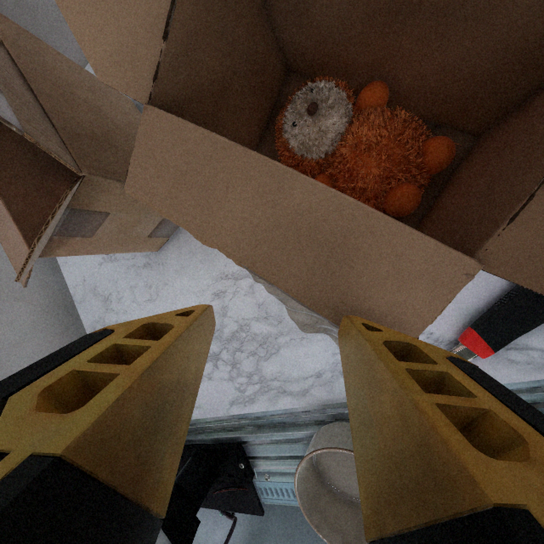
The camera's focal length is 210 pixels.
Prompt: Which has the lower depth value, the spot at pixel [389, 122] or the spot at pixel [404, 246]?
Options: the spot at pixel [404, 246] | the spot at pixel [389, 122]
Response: the spot at pixel [404, 246]

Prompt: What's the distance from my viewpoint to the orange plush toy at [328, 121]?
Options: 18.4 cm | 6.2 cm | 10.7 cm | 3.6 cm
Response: 18.4 cm

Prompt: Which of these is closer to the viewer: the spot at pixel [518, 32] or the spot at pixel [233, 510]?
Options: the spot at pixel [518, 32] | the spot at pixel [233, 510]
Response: the spot at pixel [518, 32]

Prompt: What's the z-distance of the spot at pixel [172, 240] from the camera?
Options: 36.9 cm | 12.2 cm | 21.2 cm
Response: 36.9 cm

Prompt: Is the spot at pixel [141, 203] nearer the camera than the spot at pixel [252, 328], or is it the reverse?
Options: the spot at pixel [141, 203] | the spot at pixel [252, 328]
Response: the spot at pixel [141, 203]

